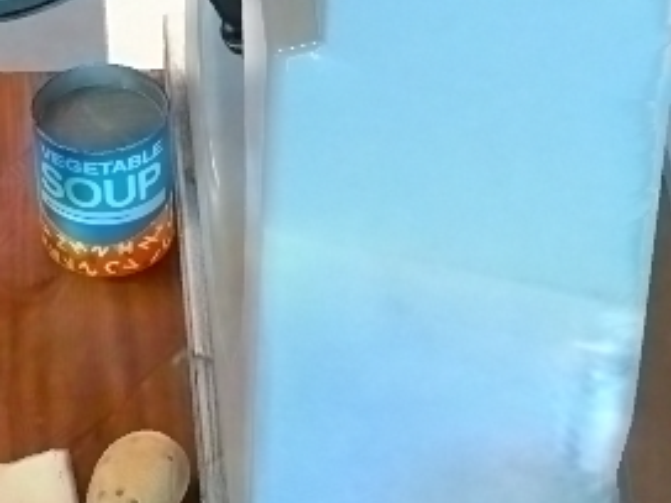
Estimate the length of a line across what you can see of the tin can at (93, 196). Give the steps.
Physical span ≈ 6.3 cm
Edges: (39, 201), (172, 191)
Span in pixels = √((172 − 39)² + (201 − 191)²) = 133 px
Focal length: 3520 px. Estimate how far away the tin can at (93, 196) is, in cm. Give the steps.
Distance from the camera = focal length × physical span ÷ span in pixels = 3520 × 6.3 ÷ 133 = 166.7 cm
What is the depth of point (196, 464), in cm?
161.2
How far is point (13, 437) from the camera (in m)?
1.61
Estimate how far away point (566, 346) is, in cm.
137.6
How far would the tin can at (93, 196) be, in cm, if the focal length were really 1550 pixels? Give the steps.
Distance from the camera = focal length × physical span ÷ span in pixels = 1550 × 6.3 ÷ 133 = 73.4 cm
